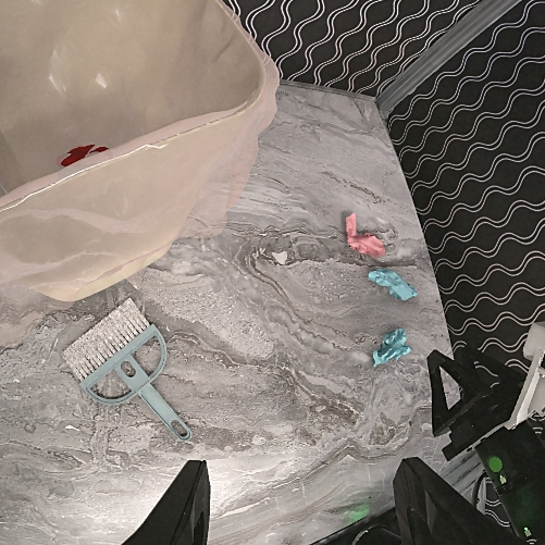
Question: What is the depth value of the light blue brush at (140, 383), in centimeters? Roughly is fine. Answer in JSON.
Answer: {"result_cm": 34}

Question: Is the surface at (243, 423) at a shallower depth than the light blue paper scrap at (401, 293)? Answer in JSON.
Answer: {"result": true}

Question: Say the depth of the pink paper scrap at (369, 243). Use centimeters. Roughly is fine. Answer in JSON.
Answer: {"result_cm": 48}

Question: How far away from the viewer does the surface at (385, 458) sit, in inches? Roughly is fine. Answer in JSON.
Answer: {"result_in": 17}

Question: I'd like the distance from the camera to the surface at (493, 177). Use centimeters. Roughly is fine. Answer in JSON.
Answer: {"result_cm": 47}

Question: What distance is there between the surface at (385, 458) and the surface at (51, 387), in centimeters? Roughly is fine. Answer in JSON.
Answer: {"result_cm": 45}

